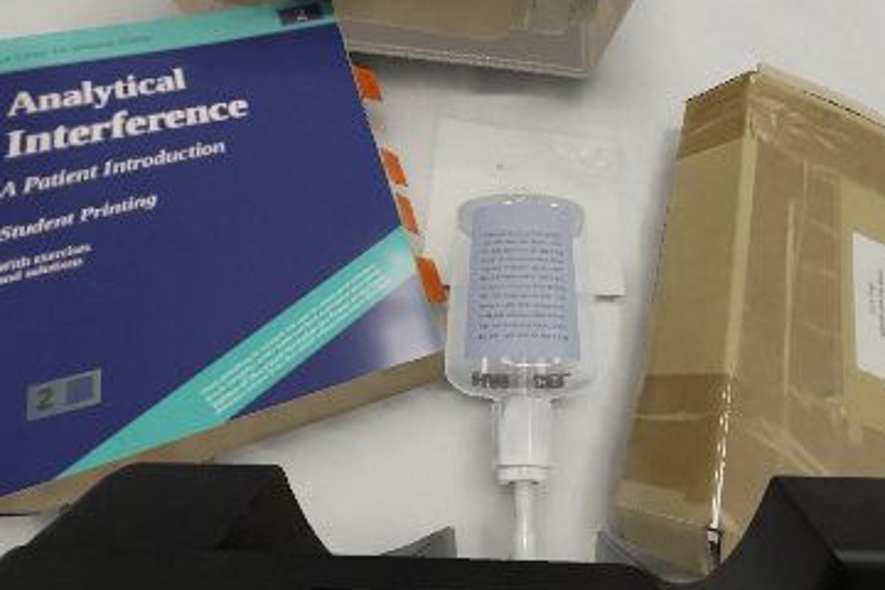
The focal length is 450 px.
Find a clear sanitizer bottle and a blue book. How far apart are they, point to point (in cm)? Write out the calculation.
Clear sanitizer bottle: pixel (529, 320), depth ≈ 20.6 cm
Blue book: pixel (249, 222), depth ≈ 21.4 cm
Difference across the image ≈ 13.9 cm
Depth difference = 21.4 − 20.6 = 0.8 cm
Straight-line distance = √(difference across the image² + depth difference²) = √(13.9² + 0.8²) = 13.9 cm
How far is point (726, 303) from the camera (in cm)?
20.2
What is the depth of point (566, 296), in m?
0.21
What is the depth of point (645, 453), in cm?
19.2
